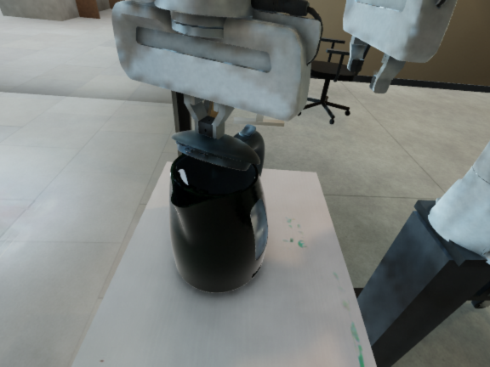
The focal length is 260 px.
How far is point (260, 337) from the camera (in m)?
0.378
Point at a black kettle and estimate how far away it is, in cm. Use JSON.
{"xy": [219, 205], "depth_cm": 30.9}
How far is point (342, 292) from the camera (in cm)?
44.6
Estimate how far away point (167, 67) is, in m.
0.259
